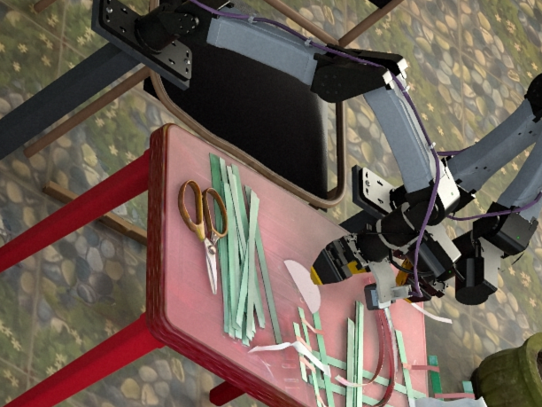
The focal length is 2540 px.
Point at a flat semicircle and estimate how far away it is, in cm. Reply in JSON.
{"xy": [304, 285], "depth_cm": 423.3}
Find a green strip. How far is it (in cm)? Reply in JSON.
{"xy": [251, 226], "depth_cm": 418.8}
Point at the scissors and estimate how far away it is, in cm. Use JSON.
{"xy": [209, 252], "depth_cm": 406.6}
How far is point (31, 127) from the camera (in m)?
4.343
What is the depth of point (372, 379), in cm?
424.6
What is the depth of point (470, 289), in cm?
426.0
